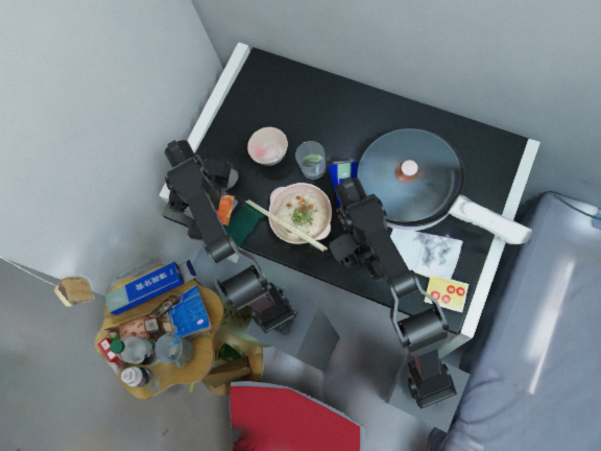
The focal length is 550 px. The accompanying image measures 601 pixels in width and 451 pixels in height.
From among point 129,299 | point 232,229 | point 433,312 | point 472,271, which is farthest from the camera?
point 129,299

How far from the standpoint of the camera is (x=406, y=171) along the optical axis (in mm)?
1265

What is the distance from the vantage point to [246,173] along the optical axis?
149.3cm

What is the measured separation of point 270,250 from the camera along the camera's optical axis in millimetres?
1420

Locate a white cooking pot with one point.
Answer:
(467, 213)

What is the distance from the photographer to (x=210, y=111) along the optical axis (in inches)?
61.66

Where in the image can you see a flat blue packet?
(191, 306)

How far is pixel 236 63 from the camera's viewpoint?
160.2 centimetres

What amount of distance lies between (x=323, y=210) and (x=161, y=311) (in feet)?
1.819

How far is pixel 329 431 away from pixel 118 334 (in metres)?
0.654

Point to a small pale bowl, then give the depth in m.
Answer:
(260, 143), 1.499 m

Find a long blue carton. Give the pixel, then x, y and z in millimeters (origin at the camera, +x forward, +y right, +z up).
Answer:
[176, 277], at (1544, -348, -145)

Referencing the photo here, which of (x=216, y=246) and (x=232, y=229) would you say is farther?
(x=232, y=229)

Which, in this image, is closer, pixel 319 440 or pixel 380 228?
pixel 380 228

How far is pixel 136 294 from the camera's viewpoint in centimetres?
154.4

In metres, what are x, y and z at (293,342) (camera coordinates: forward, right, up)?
(1.344, -0.017, -0.286)

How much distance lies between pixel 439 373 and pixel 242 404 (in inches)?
28.15

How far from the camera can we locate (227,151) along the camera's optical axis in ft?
4.990

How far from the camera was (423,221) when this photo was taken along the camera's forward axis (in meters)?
1.271

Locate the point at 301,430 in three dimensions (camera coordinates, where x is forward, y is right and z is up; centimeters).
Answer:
(157.0, 0.1, -58.2)

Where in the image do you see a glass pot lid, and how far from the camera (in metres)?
(409, 183), 1.283 metres

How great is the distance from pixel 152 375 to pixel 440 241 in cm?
84.8

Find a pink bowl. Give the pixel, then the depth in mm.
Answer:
[280, 192], 1405 mm
